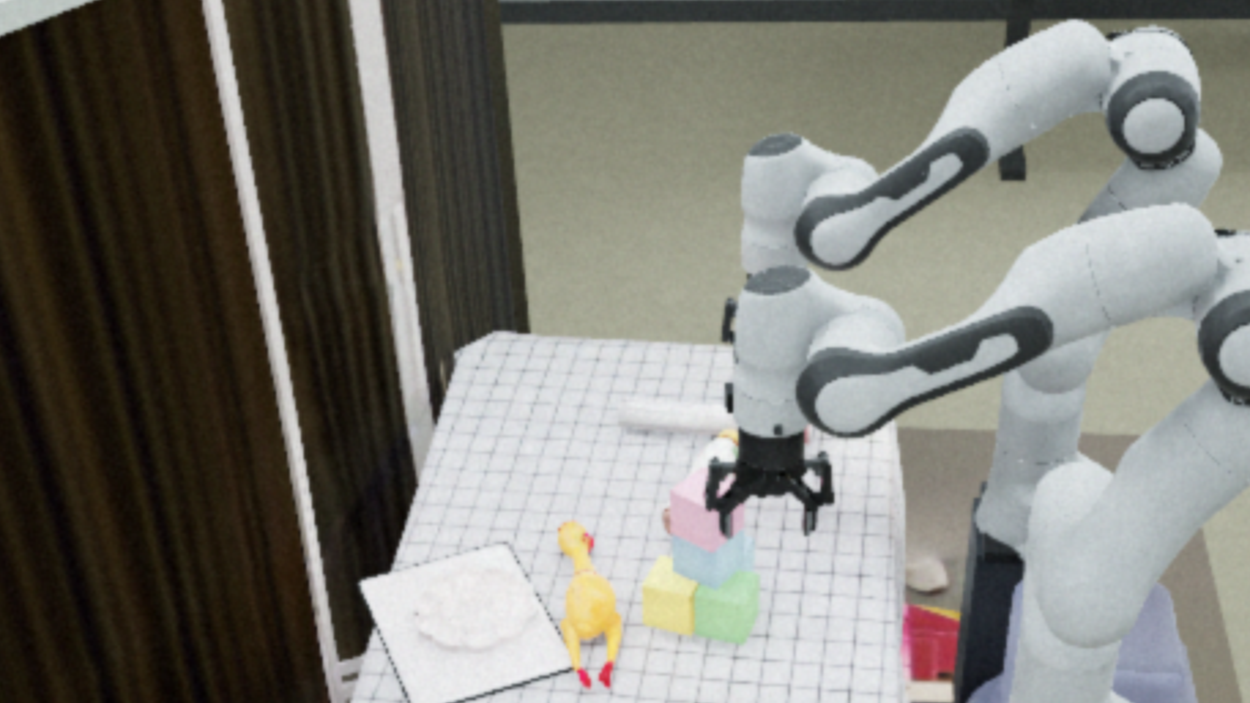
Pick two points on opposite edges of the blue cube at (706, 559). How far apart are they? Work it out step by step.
Actual span ≈ 9.6 cm
Edge pixels: (672, 559), (743, 559)
Span in the image = 743 - 672 = 71 px
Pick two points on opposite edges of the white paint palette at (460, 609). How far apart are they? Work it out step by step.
Actual span ≈ 17.7 cm
Edge pixels: (413, 609), (538, 609)
Span in the image = 538 - 413 = 125 px
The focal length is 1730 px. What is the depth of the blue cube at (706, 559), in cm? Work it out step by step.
Depth = focal length · actual span / span in the image = 1730 · 9.6 / 71 = 233.9 cm
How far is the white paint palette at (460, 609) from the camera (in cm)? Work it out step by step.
Depth = focal length · actual span / span in the image = 1730 · 17.7 / 125 = 245.0 cm
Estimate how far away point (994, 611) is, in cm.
252.2
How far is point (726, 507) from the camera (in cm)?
199.7
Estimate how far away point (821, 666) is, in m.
2.30
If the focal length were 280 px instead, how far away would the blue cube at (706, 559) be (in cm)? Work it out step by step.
Depth = focal length · actual span / span in the image = 280 · 9.6 / 71 = 37.9 cm
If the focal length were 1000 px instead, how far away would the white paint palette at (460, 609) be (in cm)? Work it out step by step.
Depth = focal length · actual span / span in the image = 1000 · 17.7 / 125 = 141.6 cm
